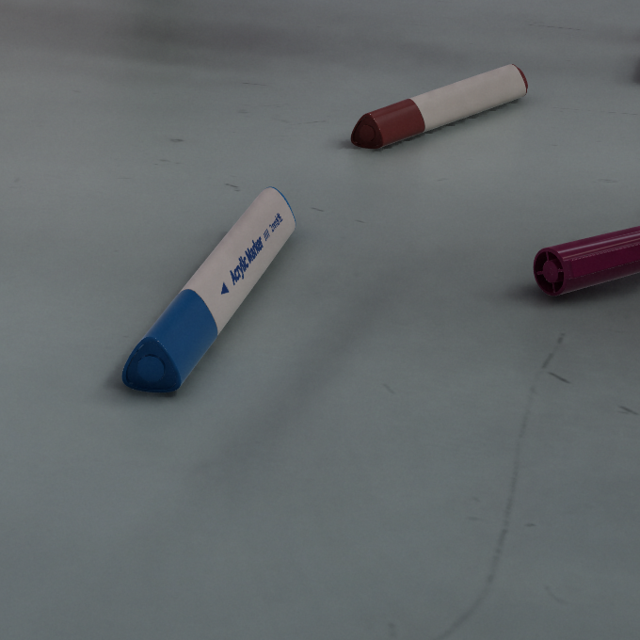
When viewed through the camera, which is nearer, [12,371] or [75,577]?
[75,577]

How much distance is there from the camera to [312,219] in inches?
17.20

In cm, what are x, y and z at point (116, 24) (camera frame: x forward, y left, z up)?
(72.6, 9.2, 13.3)

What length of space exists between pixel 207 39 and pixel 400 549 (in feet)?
1.567

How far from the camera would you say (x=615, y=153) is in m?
0.539

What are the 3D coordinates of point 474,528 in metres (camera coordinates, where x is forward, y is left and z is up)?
(0.266, -0.025, -0.034)

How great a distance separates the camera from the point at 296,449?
290 millimetres

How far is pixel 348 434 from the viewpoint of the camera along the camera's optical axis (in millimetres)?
299

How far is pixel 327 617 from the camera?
234 millimetres

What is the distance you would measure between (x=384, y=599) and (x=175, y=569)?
0.032m

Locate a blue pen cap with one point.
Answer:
[169, 346]

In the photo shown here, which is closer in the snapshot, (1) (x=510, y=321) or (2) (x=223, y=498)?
(2) (x=223, y=498)

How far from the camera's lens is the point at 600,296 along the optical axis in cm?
39.0

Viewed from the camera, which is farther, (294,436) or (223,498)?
(294,436)

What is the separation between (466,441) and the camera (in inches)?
11.80

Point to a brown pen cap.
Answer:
[398, 129]

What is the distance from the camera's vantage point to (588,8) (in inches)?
34.30

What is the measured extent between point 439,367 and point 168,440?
70mm

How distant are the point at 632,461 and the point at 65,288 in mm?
138

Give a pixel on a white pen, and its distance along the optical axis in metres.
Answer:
[267,232], 0.391 metres
